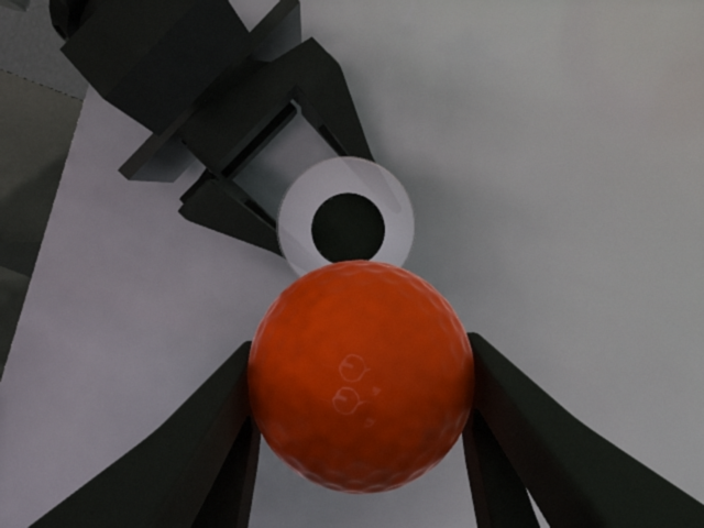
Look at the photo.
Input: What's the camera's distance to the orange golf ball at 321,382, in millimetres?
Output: 70
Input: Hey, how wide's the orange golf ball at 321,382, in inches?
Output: 1.5
